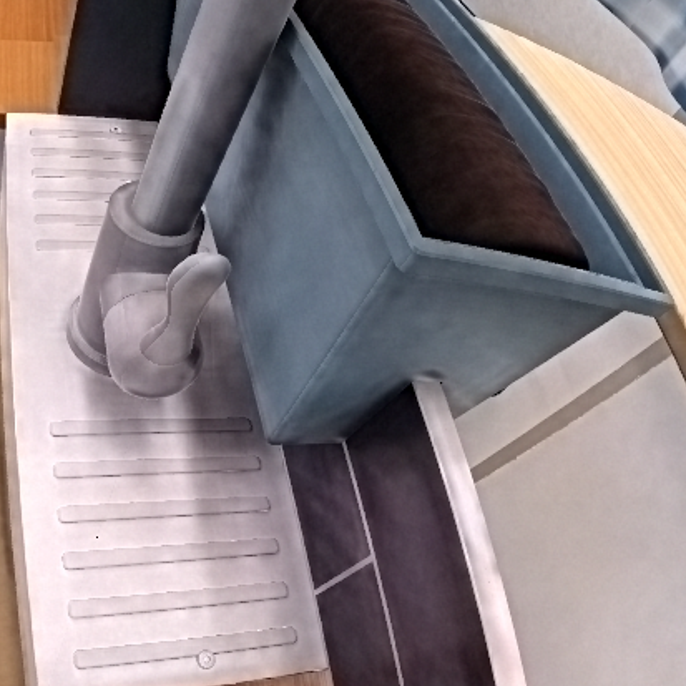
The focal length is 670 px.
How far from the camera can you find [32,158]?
33.3cm

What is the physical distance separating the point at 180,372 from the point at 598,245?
14.8 cm

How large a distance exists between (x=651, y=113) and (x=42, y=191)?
0.695m

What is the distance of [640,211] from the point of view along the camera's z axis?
1.641 ft

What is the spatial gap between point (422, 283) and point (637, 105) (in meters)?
0.697

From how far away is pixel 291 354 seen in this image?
8.20 inches

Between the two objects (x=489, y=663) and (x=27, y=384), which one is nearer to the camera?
(x=489, y=663)

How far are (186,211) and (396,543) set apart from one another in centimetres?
13.2

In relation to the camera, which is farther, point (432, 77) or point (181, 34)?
point (181, 34)

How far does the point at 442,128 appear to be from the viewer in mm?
210

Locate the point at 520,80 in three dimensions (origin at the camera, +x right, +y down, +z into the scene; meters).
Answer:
(0.070, -0.100, 0.241)

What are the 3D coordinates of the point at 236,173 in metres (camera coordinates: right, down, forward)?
(-0.037, -0.064, 0.247)

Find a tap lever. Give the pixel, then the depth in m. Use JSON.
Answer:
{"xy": [148, 364], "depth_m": 0.223}

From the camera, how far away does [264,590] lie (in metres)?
0.249

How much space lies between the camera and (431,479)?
20.3 cm

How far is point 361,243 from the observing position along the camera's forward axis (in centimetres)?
16.4

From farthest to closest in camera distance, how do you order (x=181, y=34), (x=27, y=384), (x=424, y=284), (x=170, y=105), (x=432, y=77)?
(x=181, y=34), (x=27, y=384), (x=432, y=77), (x=170, y=105), (x=424, y=284)

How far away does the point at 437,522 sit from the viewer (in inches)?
7.79
